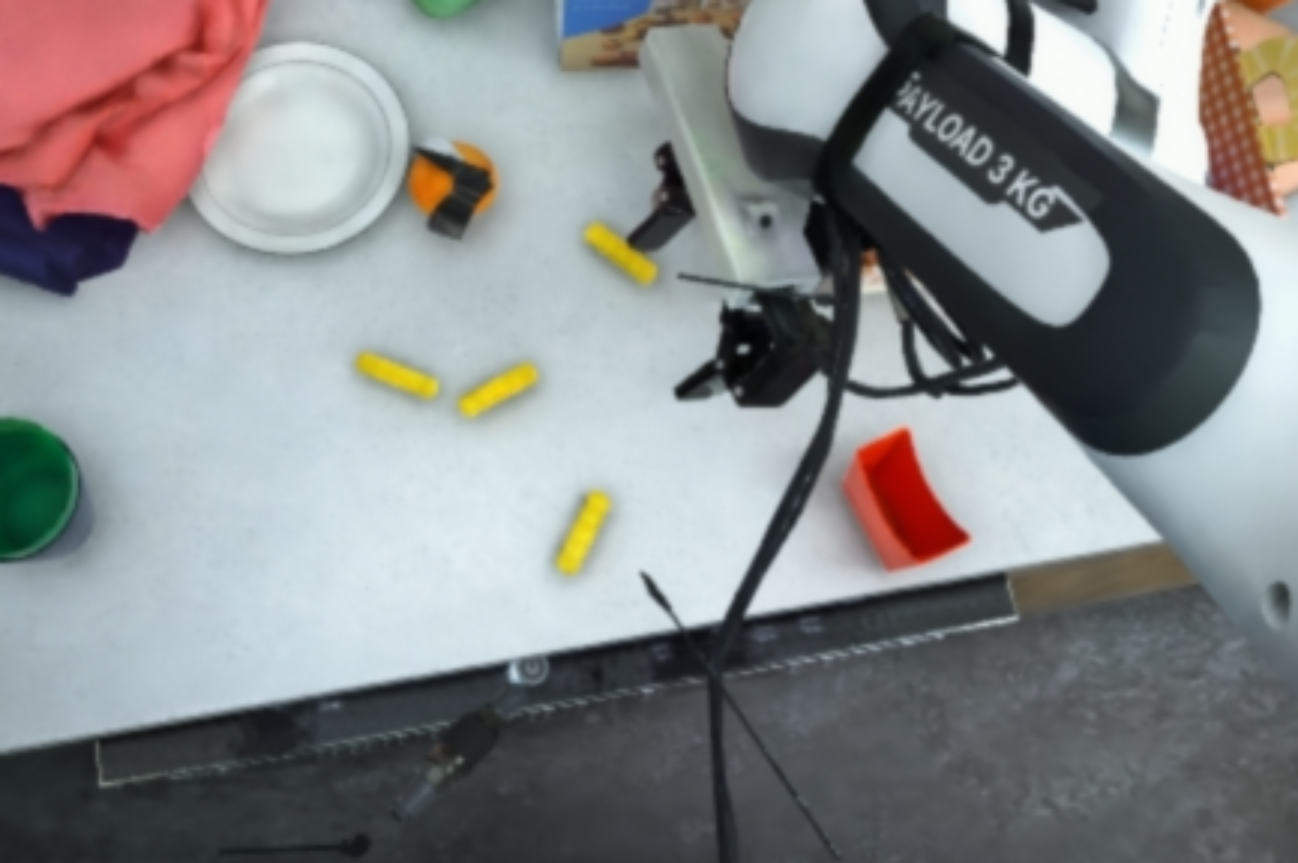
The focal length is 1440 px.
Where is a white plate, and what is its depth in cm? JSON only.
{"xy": [289, 145], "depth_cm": 97.4}
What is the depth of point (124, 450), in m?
0.908
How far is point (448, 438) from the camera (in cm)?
91.3
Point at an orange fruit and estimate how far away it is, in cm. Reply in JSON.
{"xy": [460, 184], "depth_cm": 92.1}
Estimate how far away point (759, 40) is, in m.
0.493
